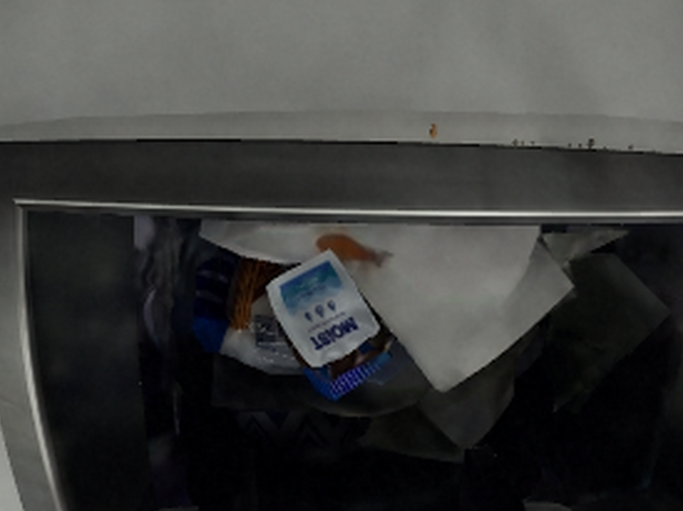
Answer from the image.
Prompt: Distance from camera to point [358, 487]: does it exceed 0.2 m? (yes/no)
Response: yes

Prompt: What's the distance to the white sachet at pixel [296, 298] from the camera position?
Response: It's about 26.2 cm away.

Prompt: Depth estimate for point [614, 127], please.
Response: 10.7 cm, roughly.

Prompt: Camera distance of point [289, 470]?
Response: Depth: 43.3 cm.

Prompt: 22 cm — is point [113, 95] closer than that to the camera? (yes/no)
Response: yes

